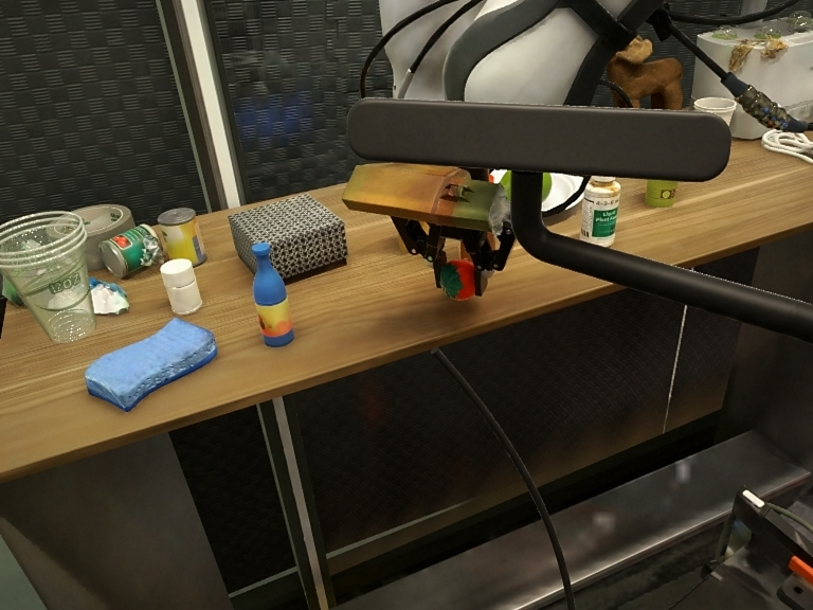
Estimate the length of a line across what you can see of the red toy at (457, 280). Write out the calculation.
Actual size: about 4.2 cm
Edges: (457, 259), (457, 299)
Apparent size = 299 - 259 = 40 px
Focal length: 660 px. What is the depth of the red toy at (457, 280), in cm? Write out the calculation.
Depth = focal length * actual size / apparent size = 660 * 4.2 / 40 = 69.3 cm
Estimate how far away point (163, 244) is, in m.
0.903
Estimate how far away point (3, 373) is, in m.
0.673
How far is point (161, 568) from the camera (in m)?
0.853
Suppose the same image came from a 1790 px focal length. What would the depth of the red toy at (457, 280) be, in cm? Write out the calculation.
Depth = focal length * actual size / apparent size = 1790 * 4.2 / 40 = 187.9 cm
